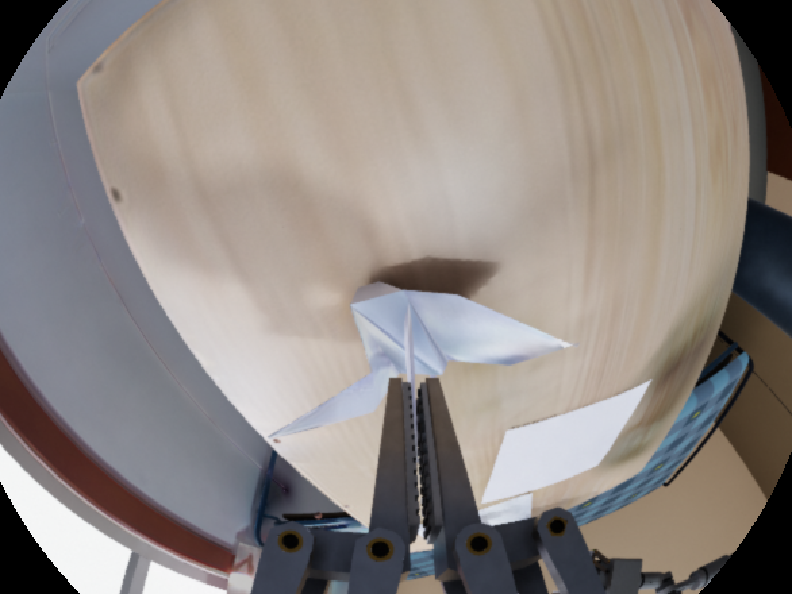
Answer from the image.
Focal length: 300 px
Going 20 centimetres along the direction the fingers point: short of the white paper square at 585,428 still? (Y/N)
N.
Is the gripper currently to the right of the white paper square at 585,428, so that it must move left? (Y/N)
N.
